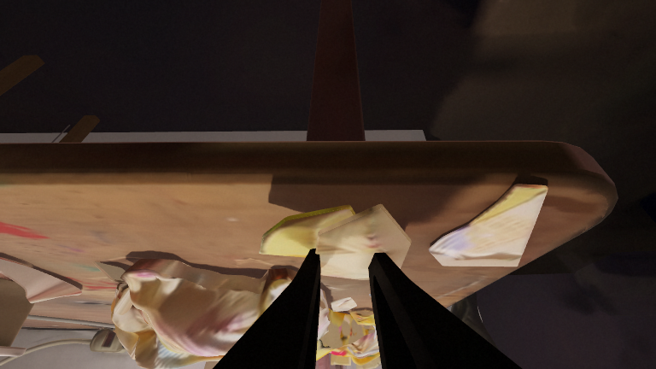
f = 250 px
(1) Alignment to the pinkish-white strip at (41, 283), two components please: lateral and vertical. (in inches) No need to be exact.
Solution: 10 in to the left, 3 in down
(2) Along the gripper's pointing direction, how far is the fingertip plane from the pinkish-white strip at (41, 283) (inches)? No need to be exact.
Solution: 2 in
